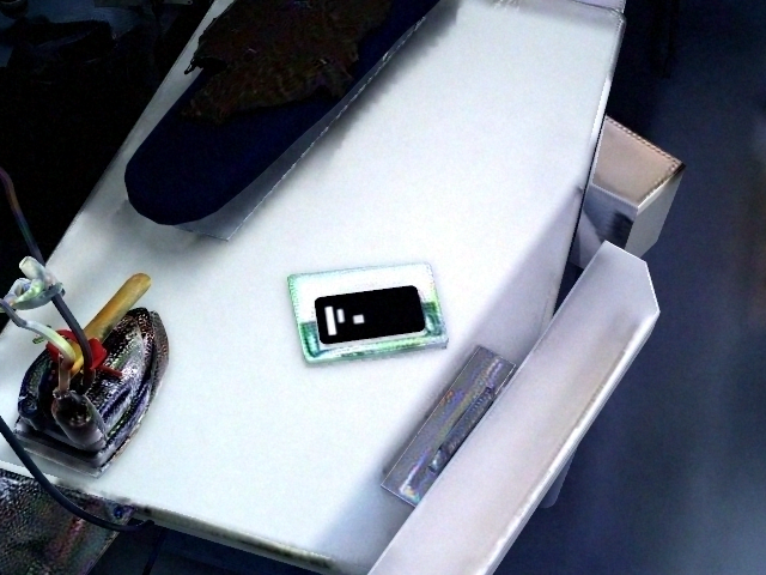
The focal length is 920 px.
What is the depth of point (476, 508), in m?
1.142
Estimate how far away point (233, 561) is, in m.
1.838
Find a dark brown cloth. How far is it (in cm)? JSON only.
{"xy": [260, 64], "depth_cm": 140.7}
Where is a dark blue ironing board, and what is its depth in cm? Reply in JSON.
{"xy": [257, 153], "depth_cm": 134.2}
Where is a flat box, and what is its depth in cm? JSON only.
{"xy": [391, 273], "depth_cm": 140.0}
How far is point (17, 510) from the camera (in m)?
1.173
